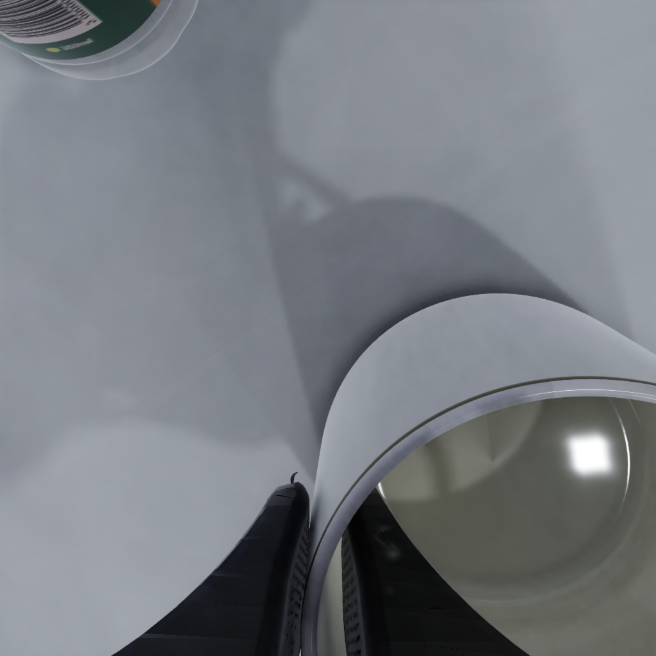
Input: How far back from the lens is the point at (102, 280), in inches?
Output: 7.1 inches
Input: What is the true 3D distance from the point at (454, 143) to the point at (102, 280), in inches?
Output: 4.3 inches
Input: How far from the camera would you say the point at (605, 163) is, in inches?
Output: 6.5 inches
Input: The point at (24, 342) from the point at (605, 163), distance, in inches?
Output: 6.9 inches
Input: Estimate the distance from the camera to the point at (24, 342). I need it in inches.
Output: 7.3 inches
